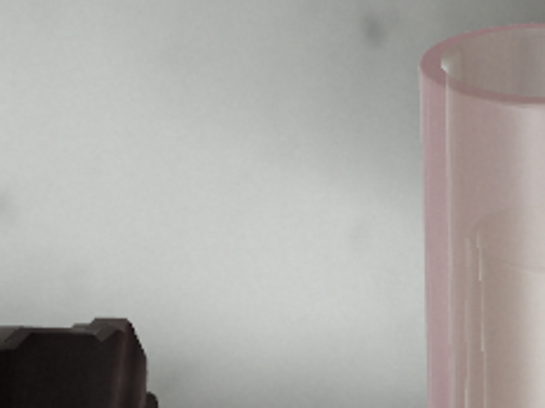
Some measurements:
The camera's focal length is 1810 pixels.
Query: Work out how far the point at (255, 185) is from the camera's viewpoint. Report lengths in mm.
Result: 113 millimetres
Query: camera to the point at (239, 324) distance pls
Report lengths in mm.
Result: 117 millimetres
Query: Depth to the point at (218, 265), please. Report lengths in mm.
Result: 115 millimetres
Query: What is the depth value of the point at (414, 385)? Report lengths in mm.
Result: 117 millimetres
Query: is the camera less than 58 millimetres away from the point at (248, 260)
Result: no
